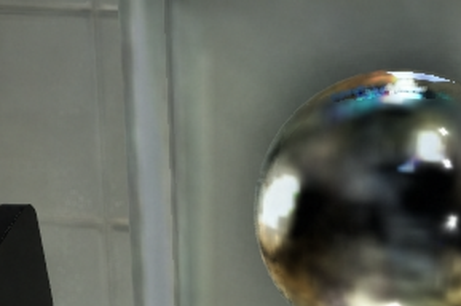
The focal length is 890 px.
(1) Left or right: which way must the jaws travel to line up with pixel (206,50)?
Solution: left
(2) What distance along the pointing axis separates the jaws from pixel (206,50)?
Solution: roughly 3.6 cm
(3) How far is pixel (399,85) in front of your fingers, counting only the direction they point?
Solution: roughly 1.0 cm
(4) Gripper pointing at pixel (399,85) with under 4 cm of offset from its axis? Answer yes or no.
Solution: yes
